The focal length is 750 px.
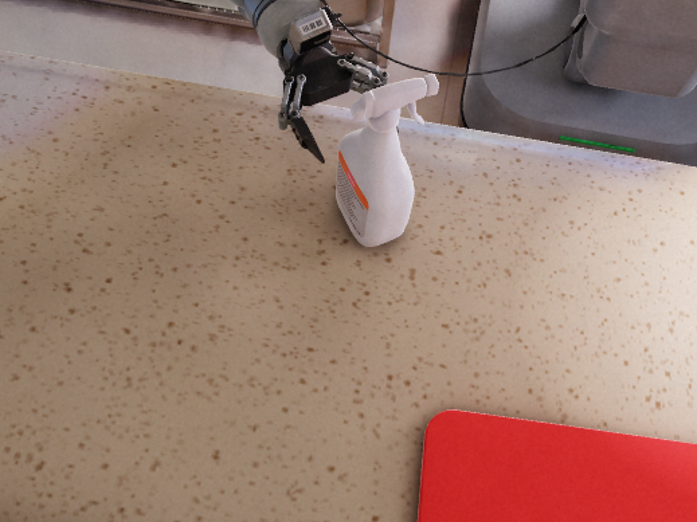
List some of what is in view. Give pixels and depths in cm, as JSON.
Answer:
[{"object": "white spray bottle", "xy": [371, 175], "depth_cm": 78.2}]

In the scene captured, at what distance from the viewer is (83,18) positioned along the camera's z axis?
204.8cm

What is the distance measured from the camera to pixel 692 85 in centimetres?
142.9

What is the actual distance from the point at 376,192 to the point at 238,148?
24.5 centimetres

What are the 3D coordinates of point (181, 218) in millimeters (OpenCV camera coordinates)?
(-202, -52, 906)

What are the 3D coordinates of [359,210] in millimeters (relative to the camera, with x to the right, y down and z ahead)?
(11, -56, 835)

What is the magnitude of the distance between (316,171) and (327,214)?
62mm

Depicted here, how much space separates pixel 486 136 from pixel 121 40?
138.8cm

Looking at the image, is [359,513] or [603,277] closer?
[359,513]

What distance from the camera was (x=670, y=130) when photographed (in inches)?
64.68

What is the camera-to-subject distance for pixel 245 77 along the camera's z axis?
1982 millimetres

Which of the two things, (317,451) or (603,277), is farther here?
(603,277)

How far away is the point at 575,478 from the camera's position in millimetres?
778

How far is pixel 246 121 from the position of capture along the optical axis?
0.969 meters

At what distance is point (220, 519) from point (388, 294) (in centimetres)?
30.7

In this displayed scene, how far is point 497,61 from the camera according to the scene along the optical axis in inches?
67.03

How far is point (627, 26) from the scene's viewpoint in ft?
4.242

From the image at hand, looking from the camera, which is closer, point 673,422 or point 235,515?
point 235,515
